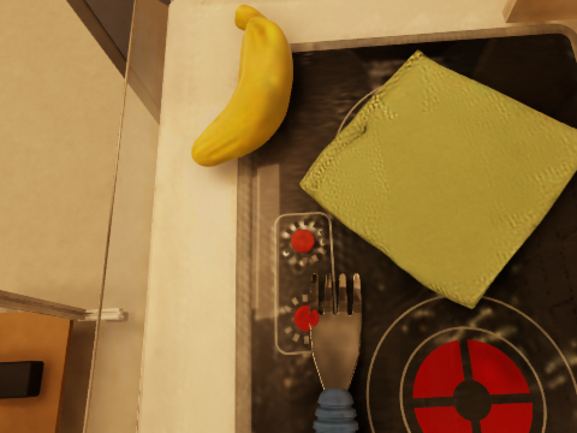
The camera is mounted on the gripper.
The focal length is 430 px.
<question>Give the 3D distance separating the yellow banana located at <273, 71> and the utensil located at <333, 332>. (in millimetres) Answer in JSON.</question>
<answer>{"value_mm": 131}</answer>
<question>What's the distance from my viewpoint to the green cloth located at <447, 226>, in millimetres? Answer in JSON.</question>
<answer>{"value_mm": 203}</answer>
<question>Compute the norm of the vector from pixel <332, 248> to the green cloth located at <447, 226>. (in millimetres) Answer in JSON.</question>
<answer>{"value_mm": 56}</answer>
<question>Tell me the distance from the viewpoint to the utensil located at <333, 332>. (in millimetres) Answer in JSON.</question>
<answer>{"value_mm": 197}</answer>
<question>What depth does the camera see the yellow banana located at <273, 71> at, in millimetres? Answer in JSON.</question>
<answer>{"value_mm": 219}</answer>
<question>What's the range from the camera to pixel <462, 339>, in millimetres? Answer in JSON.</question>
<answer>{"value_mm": 192}</answer>
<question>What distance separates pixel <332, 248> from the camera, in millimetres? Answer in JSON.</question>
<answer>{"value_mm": 212}</answer>
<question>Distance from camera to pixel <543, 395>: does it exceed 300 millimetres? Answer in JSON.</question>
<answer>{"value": false}</answer>
